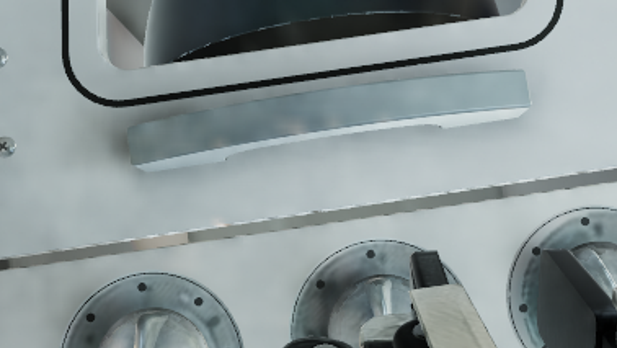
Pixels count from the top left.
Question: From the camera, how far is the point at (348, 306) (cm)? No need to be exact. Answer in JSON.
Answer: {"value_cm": 22}

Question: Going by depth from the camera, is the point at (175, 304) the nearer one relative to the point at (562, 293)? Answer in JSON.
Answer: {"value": false}

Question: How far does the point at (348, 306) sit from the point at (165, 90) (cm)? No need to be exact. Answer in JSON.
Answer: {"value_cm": 9}

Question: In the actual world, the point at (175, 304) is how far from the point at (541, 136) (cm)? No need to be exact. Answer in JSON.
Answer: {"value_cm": 13}

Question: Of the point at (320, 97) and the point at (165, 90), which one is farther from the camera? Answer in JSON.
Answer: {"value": "point at (165, 90)"}

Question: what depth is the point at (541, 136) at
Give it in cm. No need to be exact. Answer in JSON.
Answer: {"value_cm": 23}

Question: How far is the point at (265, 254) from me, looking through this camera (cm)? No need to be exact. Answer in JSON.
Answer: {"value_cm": 24}

